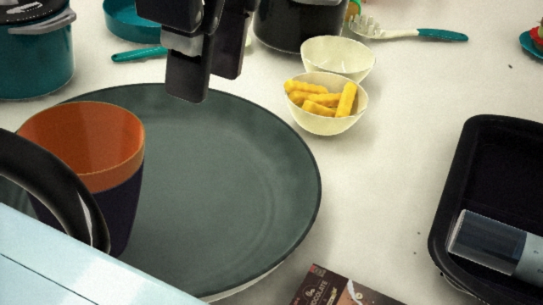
Prompt: Which is nearer to us in this shot, the water bottle near <500, 237> or the pasta server near <432, 32>?
Response: The water bottle

Prompt: depth check: the cream bowl near <345, 54> beyond the toy fry near <341, 108>?
Response: Yes

Prompt: From the camera, how far is the surface at <402, 20>?
Response: 80.0 cm

